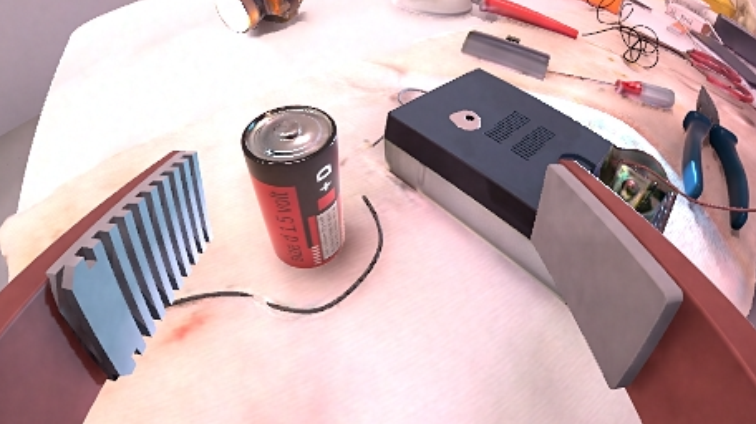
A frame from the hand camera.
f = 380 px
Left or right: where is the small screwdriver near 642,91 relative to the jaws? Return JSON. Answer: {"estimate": "right"}
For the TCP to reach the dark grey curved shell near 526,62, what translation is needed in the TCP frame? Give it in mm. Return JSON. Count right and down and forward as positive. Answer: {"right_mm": 115, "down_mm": -7, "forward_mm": 219}
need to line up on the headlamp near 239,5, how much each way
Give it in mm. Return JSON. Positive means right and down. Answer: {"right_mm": -122, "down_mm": -53}
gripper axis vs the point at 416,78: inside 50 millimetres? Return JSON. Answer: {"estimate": true}
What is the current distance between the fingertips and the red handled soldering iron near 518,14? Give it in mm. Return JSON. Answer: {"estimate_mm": 349}
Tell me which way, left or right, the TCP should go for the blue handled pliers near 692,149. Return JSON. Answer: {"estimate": "right"}
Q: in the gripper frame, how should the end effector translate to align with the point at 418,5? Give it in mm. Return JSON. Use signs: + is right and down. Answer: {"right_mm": 40, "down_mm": -48}
